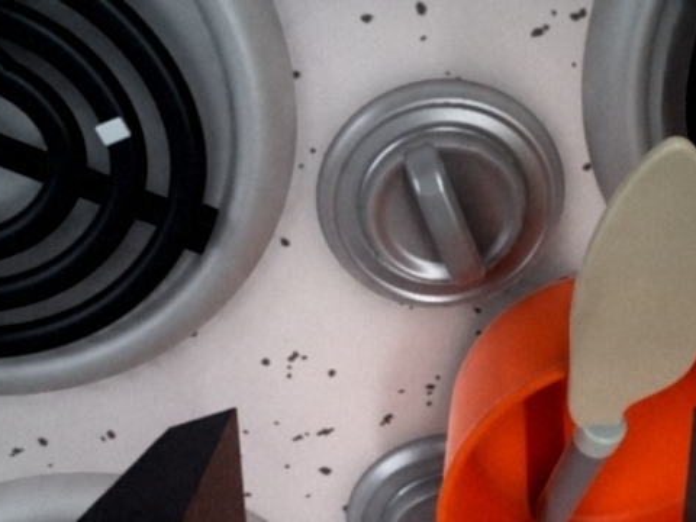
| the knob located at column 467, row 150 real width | 5.5 cm. |
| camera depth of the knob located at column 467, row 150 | 20.4 cm. |
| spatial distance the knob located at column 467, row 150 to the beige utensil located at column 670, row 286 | 6.3 cm. |
